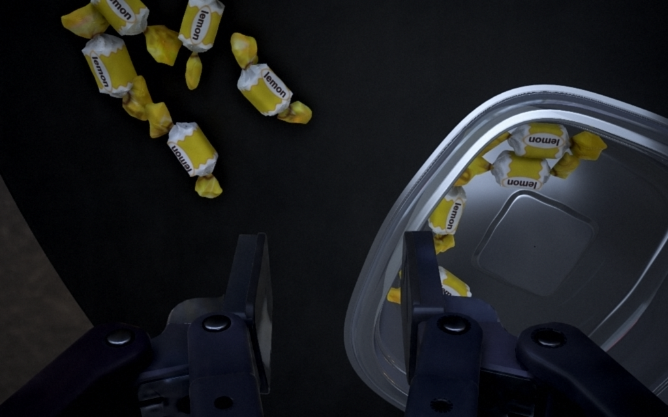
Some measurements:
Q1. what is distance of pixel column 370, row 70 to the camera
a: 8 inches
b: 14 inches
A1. b

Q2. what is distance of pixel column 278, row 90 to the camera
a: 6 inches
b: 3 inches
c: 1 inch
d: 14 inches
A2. d

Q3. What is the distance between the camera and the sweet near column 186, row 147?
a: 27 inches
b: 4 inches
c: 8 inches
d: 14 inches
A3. d

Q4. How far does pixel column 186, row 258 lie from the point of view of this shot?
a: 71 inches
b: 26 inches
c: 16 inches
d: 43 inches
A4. c

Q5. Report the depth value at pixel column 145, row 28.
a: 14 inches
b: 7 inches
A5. a

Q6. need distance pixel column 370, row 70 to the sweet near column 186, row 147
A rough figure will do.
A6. 4 inches

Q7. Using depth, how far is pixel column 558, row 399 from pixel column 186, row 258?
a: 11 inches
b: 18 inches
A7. a

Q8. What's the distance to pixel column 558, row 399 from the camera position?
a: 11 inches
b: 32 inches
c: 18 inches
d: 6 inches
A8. d

